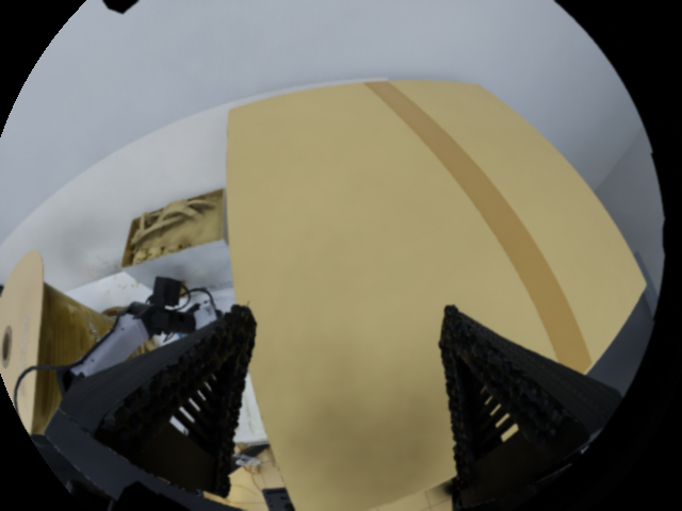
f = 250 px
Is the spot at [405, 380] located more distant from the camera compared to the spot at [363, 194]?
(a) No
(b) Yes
a
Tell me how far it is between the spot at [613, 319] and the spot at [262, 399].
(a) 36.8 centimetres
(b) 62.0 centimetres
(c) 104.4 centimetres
a
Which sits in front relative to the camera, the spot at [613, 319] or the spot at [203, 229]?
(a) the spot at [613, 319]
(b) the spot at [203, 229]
a
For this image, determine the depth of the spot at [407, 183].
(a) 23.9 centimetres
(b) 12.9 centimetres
a
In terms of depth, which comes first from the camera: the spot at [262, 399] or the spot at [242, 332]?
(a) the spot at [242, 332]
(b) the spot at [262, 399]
a
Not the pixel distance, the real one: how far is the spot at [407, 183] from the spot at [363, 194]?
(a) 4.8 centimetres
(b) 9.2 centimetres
a
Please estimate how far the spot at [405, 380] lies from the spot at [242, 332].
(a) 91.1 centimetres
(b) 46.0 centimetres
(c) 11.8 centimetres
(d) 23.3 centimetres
c
